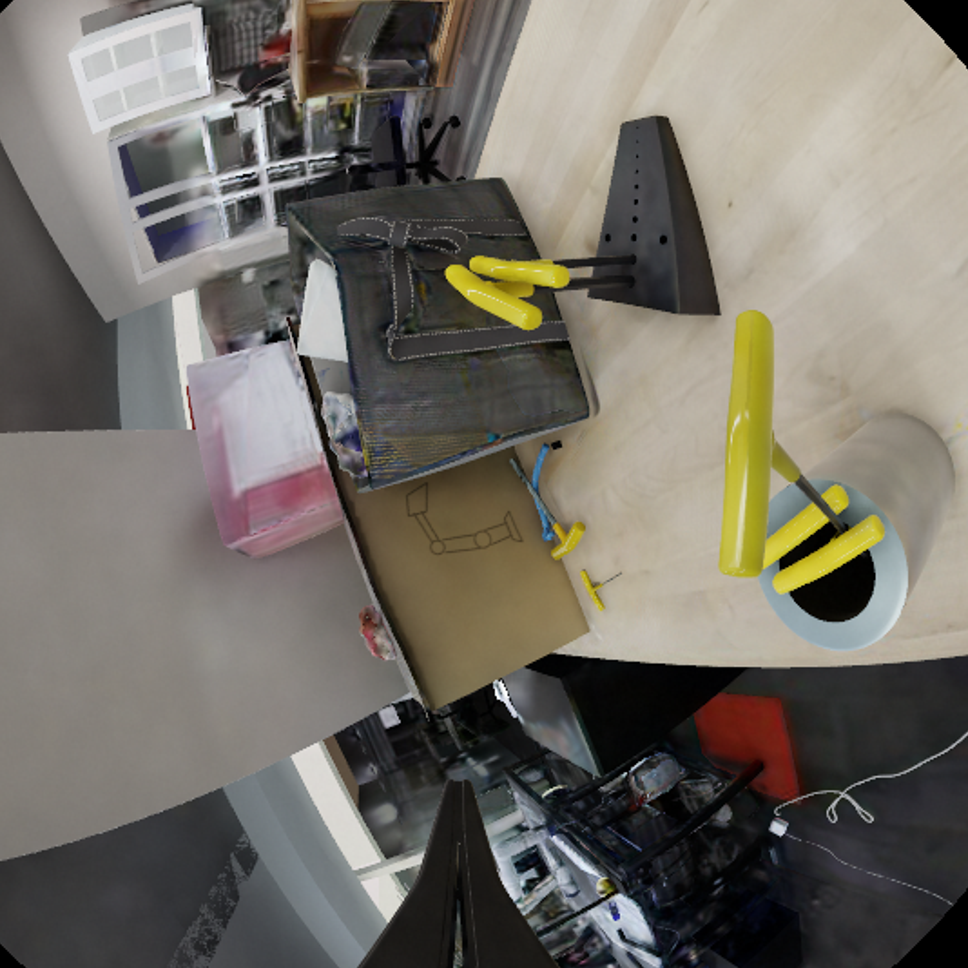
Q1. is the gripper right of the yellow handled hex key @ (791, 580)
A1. no

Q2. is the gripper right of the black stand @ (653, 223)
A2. no

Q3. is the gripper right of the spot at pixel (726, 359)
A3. no

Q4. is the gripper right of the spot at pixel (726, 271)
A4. no

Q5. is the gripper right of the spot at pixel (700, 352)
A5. no

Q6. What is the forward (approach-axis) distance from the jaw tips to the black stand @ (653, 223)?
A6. The black stand @ (653, 223) is 31cm ahead.

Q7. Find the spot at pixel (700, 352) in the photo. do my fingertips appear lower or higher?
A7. In the photo, the fingertips appear lower than the spot at pixel (700, 352).

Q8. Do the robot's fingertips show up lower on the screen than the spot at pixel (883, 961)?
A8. No.

